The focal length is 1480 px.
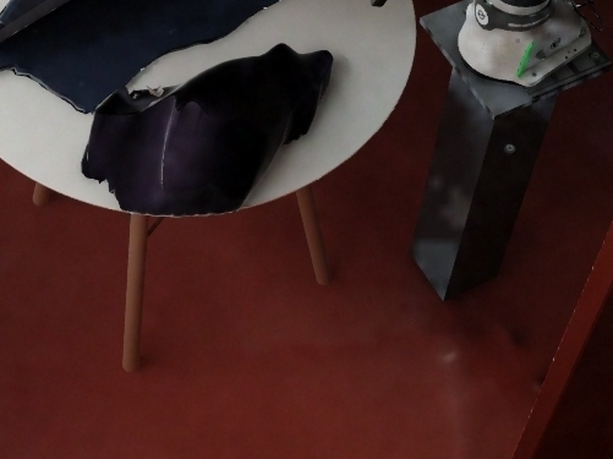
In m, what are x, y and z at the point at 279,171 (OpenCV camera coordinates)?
(-0.042, -0.090, 2.312)

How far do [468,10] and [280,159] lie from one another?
42.0 centimetres

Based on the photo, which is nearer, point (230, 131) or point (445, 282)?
point (230, 131)

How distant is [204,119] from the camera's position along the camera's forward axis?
85.67 inches

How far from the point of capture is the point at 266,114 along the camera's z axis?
2.25 meters

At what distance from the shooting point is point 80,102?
2346 millimetres

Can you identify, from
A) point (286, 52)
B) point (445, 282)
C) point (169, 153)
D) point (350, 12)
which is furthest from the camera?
point (445, 282)

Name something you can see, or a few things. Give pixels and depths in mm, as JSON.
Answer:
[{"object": "dark blue cloth", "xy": [94, 14], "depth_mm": 2447}]

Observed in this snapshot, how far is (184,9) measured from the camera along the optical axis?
97.24 inches

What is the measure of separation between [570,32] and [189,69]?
62.4 centimetres

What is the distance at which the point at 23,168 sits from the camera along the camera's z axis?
2.28 metres

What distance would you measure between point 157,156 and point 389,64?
464 millimetres

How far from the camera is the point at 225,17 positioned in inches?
97.04

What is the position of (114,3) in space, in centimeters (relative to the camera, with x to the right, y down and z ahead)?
(-32.0, -37.7, 246.4)

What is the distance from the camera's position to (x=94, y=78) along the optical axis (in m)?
2.37

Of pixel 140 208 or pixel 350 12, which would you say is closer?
pixel 140 208

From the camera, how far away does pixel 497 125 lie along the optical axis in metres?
2.52

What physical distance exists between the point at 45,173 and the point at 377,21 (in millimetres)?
621
